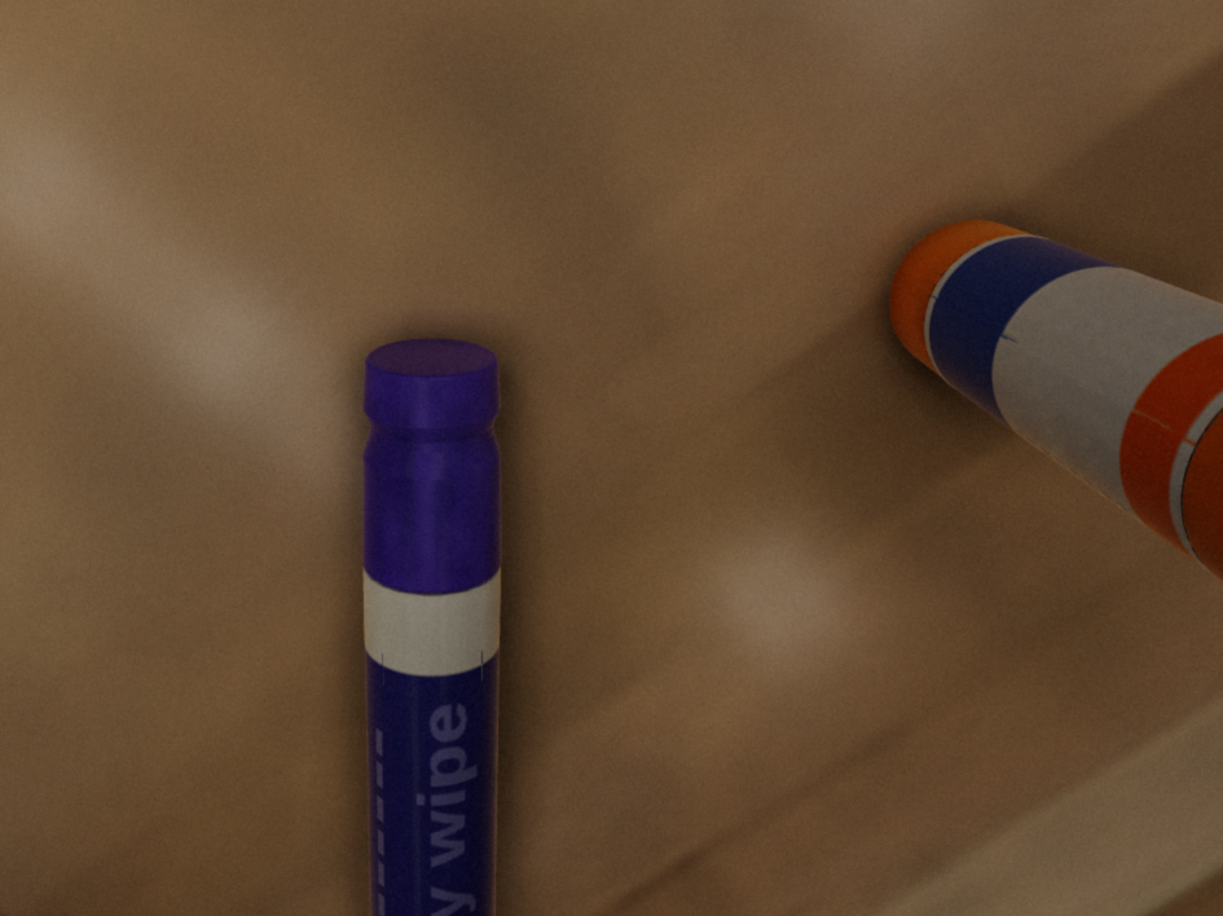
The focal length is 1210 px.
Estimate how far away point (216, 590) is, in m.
0.16
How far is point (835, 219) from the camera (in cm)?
14.8
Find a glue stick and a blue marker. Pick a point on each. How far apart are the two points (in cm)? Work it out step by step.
Glue stick: at (1129, 401), depth ≈ 10.0 cm
Blue marker: at (439, 635), depth ≈ 14.3 cm
Offset across the image ≈ 6.4 cm
Depth offset = 14.3 − 10.0 = 4.3 cm
Straight-line distance = √(offset across the image² + depth offset²) = √(6.4² + 4.3²) = 7.7 cm
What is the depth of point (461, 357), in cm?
14.1
